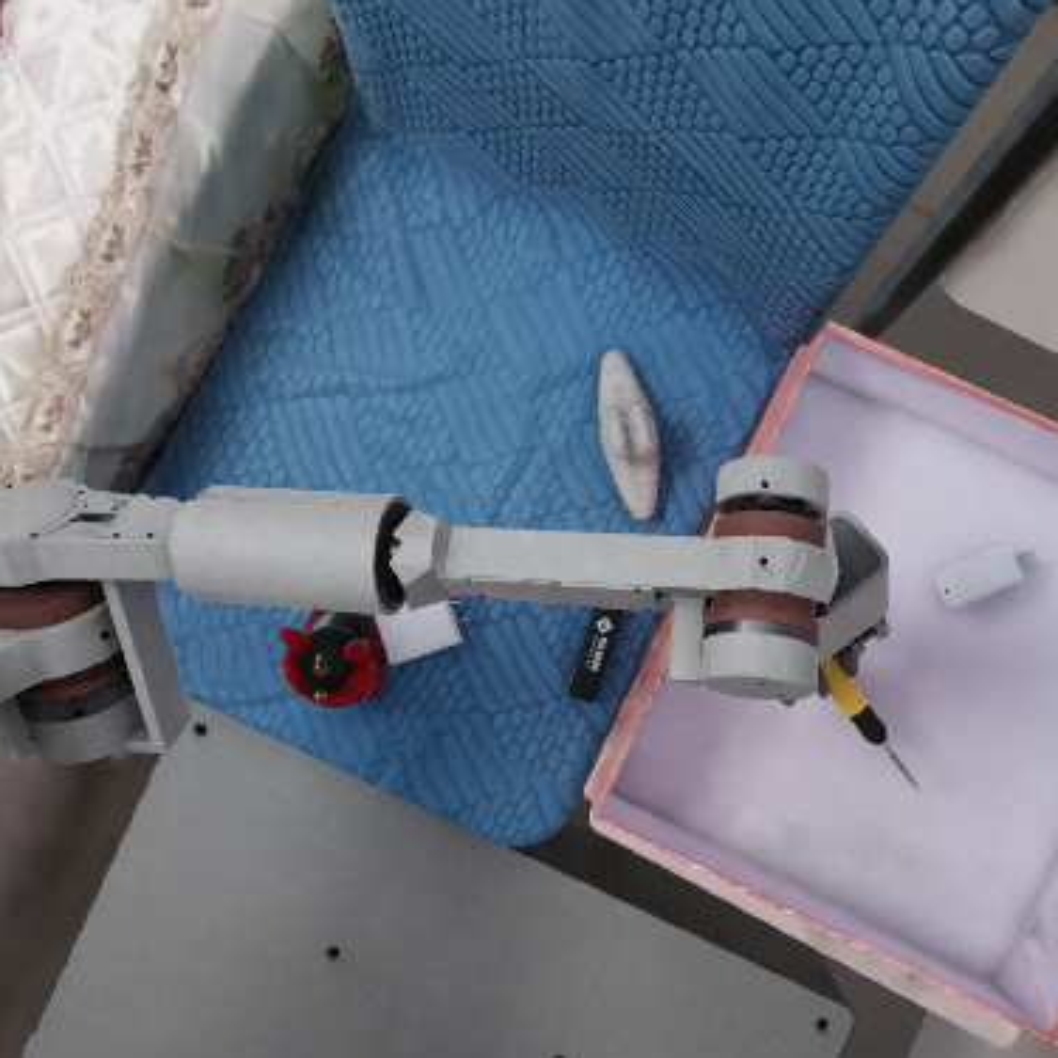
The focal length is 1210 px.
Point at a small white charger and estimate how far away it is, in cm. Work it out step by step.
Location: (960, 591)
Edges: (942, 593), (1035, 553)
Span in the image = sqrt((1035 - 942)^2 + (593 - 553)^2) = 101 px
Real span: about 6.6 cm
Depth = focal length * real span / span in the image = 1210 * 6.6 / 101 = 79.1 cm
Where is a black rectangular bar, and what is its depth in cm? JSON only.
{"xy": [602, 622], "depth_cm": 85.0}
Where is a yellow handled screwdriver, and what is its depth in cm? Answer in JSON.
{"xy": [853, 701], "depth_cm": 78.9}
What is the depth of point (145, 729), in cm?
62.1
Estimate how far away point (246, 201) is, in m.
0.815
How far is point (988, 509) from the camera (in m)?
0.847
